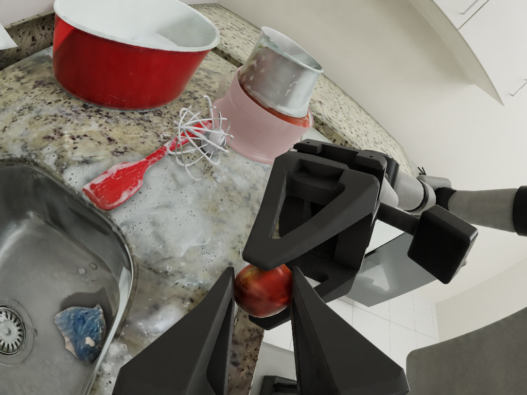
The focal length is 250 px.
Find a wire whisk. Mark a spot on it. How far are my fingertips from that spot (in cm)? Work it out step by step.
Where the fingertips would meet: at (262, 275), depth ≈ 12.0 cm
Wire whisk: at (214, 138), depth ≈ 39.2 cm
Forward = object depth − fingertip depth = 39.2 − 12.0 = 27.2 cm
Right of the fingertips ≈ -7.8 cm
Down from the fingertips ≈ -13.3 cm
Distance = √(forward² + right² + down²) = √(27.2² + (-7.8)² + (-13.3)²) = 31.3 cm
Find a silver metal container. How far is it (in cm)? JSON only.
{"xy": [275, 85], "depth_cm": 40.2}
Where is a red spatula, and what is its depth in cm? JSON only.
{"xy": [112, 192], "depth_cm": 26.7}
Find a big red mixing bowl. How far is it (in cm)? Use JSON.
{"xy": [99, 53], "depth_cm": 24.7}
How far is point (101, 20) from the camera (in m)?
0.368
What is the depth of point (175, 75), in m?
0.348
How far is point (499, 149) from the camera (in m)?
1.111
